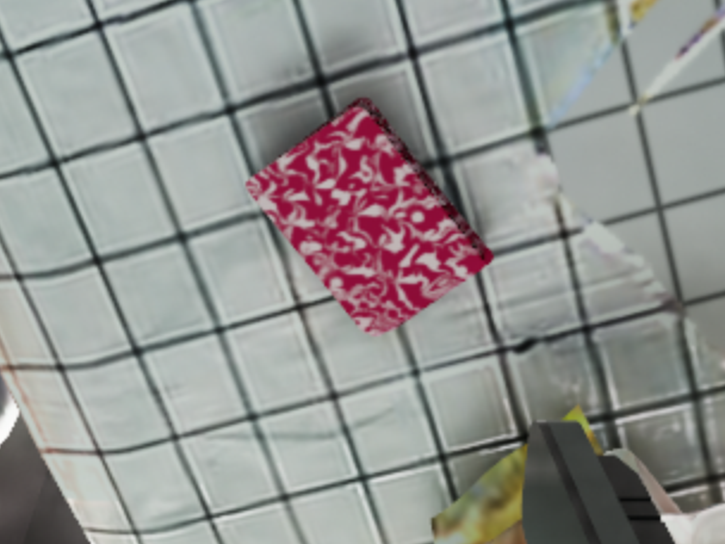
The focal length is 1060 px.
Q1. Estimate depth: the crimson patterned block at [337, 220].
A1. 43.2 centimeters

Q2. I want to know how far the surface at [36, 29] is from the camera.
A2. 40.4 centimeters

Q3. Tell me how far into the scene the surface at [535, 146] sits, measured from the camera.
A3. 44.1 centimeters

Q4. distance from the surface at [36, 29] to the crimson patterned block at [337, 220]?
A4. 14.2 centimeters

